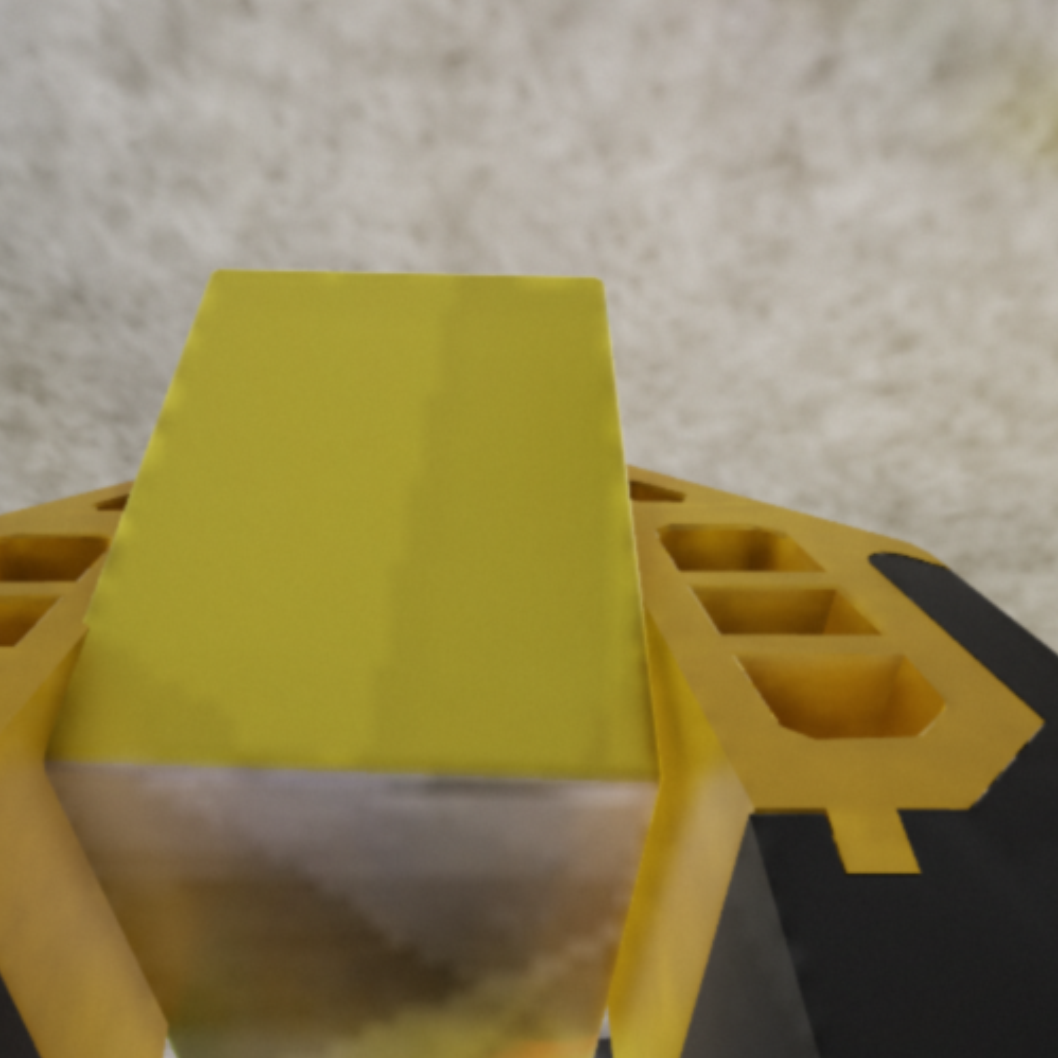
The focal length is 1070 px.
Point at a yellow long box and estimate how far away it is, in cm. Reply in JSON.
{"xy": [336, 516], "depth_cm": 8.2}
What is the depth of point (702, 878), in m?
0.063
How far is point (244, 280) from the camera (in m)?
0.106
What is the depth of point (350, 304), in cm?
10.3
